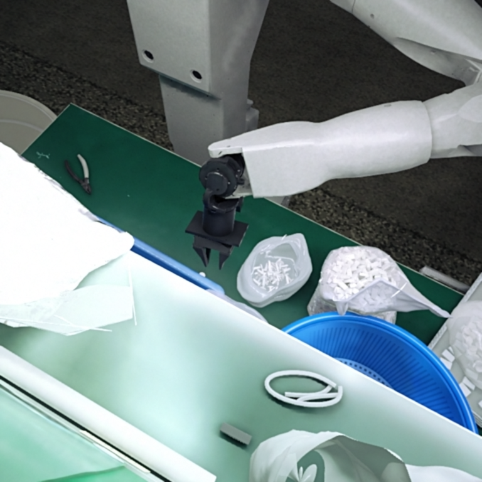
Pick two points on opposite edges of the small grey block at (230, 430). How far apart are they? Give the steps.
Real size: about 3.4 cm
Edge pixels: (221, 426), (249, 440)
Size in the image = sqrt((249 - 221)^2 + (440 - 426)^2) = 31 px
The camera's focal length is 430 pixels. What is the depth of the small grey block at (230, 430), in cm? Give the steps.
Distance = focal length * real size / size in the image = 430 * 3.4 / 31 = 47.2 cm
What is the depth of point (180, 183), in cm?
108.8
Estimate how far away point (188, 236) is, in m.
1.024
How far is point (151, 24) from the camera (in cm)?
85.1
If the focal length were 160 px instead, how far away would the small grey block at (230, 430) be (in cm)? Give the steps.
Distance = focal length * real size / size in the image = 160 * 3.4 / 31 = 17.5 cm
